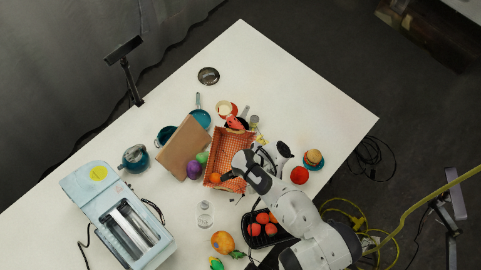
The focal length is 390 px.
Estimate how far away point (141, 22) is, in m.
2.357
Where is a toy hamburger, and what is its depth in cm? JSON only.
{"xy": [312, 160], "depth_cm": 171.7}
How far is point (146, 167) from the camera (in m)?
1.676
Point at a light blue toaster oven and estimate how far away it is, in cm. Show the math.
Location: (92, 179)
Edge pixels: (80, 166), (162, 262)
Size in the image = √((162 − 80)² + (262 − 166)²) = 126 px
Actual size ≈ 47.2 cm
Depth = focal length × actual size ÷ size in the image = 390 × 47.2 ÷ 126 = 146.1 cm
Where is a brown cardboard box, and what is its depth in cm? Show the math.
Location: (194, 140)
Edge pixels: (168, 171), (202, 126)
Size in the image = √((202 − 168)² + (171 − 126)²) = 56 px
Actual size ≈ 25.1 cm
Depth = focal length × actual size ÷ size in the image = 390 × 25.1 ÷ 56 = 174.8 cm
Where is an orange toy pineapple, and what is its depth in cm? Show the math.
Location: (223, 239)
Edge pixels: (213, 233), (240, 258)
Size in the image = √((240 − 213)² + (258 − 233)²) = 37 px
Actual size ≈ 14.5 cm
Depth = focal length × actual size ÷ size in the image = 390 × 14.5 ÷ 37 = 152.8 cm
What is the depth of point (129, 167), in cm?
163.9
